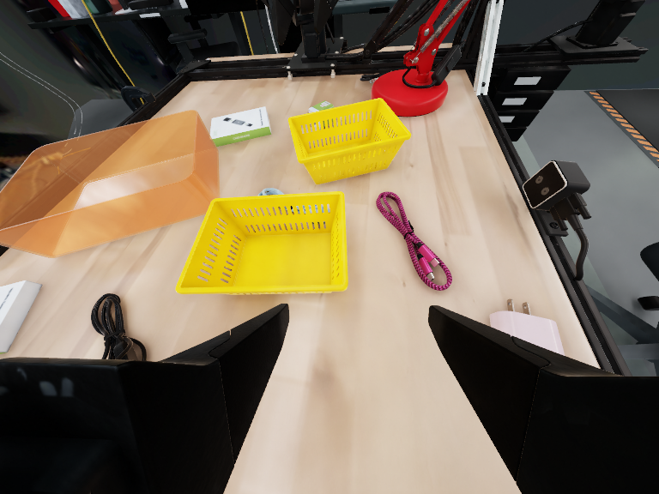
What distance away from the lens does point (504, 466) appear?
14.4 centimetres

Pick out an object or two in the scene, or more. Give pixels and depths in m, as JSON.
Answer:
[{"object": "black bundled cable", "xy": [122, 341], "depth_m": 0.197}, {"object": "magenta bundled braided cable", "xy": [411, 236], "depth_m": 0.234}, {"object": "yellow bin", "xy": [373, 159], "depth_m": 0.284}, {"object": "red desk lamp", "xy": [410, 102], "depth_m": 0.362}, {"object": "orange translucent bin", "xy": [108, 178], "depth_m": 0.359}]

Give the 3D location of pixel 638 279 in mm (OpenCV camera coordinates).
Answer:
(1477, 154, 946)

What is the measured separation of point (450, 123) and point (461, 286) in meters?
0.317

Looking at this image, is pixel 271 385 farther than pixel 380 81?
No

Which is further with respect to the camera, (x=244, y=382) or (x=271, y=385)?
(x=271, y=385)

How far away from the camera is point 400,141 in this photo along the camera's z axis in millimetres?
266

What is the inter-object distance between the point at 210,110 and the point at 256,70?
176mm

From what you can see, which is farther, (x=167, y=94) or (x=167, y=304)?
(x=167, y=94)

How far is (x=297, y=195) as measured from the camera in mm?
220

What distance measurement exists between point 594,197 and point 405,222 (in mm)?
1804

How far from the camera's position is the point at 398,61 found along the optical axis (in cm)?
46.9

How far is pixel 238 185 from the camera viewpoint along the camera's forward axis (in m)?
0.324

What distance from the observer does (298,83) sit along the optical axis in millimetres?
500

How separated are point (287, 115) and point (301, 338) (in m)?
0.442

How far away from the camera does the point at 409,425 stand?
15.9 cm

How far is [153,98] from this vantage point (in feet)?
1.524

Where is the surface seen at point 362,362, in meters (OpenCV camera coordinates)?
(0.031, 0.107, 0.184)
